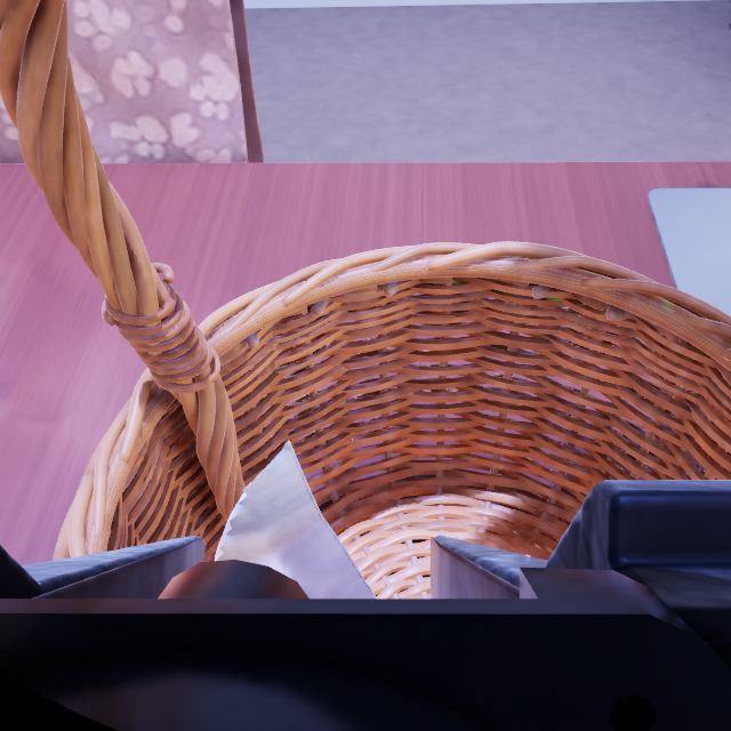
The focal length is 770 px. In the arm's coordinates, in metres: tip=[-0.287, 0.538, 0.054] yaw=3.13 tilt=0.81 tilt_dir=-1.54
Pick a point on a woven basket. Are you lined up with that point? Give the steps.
Woven basket: pixel (155, 491)
Going straight down, the gripper lands at: (326, 616)
Error right in the image ≈ -0.047 m
Error up in the image ≈ 0.042 m
Image right, in the arm's axes = (cos(yaw), sin(yaw)) = (cos(3.13), sin(3.13)) = (-1.000, 0.012)
Image up, in the arm's axes = (-sin(yaw), cos(yaw)) = (-0.012, -1.000)
Move = error right × image right + error up × image up = -0.047 × (-1.000, 0.012) + 0.042 × (-0.012, -1.000) = (0.046, -0.043) m
New position = tip + move = (-0.287, 0.538) + (0.046, -0.043) = (-0.241, 0.495) m
Length of the move = √(0.046² + (-0.043)²) = 0.063 m
Lined up (within 0.02 m)? 0.063 ≥ 0.02, so no
